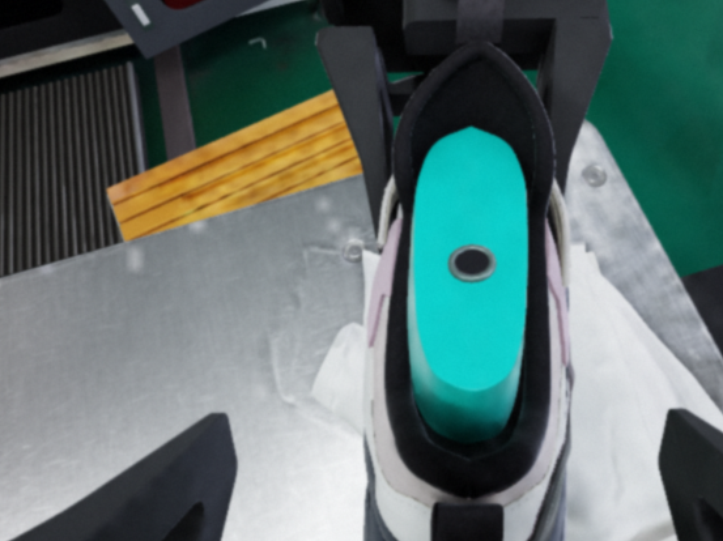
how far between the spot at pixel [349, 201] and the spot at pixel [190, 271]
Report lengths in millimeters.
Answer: ~125 millimeters.
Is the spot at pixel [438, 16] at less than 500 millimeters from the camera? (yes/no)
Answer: Yes.
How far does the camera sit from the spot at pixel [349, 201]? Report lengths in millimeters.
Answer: ~441 millimeters.
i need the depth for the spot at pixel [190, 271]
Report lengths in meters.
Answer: ~0.439 meters.
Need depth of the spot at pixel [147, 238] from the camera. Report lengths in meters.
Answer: ~0.455 meters.
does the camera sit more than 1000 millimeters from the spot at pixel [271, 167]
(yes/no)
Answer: No.
